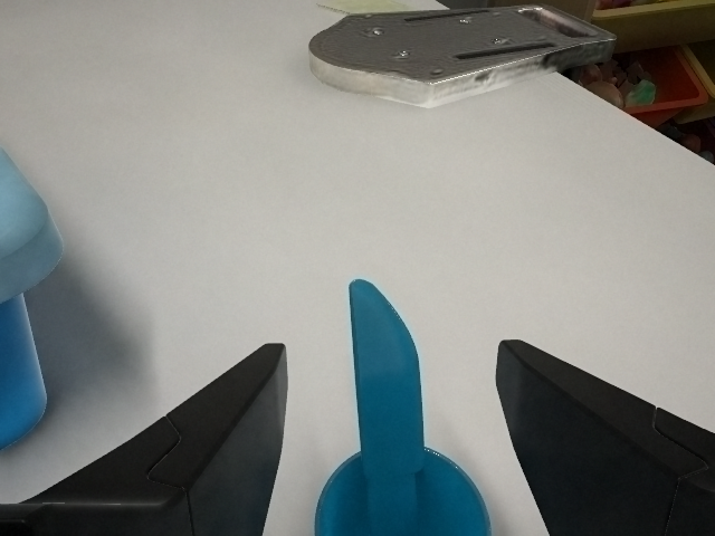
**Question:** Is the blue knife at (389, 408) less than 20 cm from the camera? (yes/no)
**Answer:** yes

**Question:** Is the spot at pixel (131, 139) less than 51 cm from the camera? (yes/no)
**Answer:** yes

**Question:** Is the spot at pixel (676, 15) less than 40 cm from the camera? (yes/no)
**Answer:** no

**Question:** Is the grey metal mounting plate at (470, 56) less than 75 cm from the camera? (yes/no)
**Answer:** yes

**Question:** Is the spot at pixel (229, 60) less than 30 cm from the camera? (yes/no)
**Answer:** no

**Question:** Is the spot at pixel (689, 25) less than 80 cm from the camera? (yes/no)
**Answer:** no

